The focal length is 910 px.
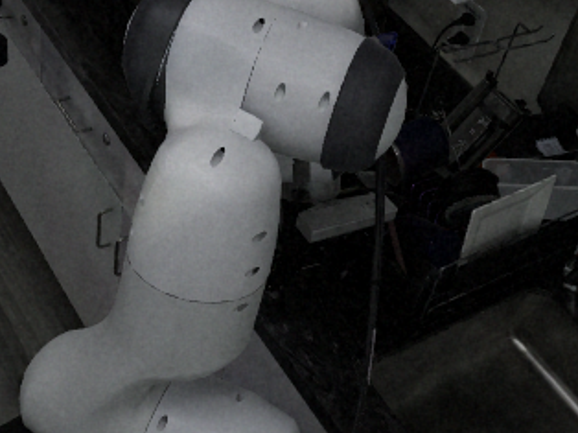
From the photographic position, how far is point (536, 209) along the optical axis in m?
1.39

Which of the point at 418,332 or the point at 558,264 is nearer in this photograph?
the point at 418,332

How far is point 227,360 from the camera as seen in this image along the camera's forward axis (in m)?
0.72

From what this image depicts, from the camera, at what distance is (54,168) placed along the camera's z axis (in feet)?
6.88

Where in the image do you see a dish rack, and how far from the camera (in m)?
[490,269], 1.387 m

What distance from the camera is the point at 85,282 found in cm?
215.0

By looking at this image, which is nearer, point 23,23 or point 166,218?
point 166,218

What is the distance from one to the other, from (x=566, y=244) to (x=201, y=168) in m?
1.02

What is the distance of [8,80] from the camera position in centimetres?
221.0

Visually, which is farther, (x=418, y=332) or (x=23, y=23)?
(x=23, y=23)

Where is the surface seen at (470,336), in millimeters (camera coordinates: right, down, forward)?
(308, 203, 1524)

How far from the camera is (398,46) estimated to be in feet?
6.13

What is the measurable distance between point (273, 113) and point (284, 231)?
56.7 centimetres

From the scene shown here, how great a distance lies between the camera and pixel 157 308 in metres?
0.68

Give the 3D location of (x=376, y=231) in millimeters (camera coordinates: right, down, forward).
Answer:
(74, 12, 758)

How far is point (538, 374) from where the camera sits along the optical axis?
1.58m

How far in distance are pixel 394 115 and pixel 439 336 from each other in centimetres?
83.9

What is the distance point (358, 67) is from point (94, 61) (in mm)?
1194
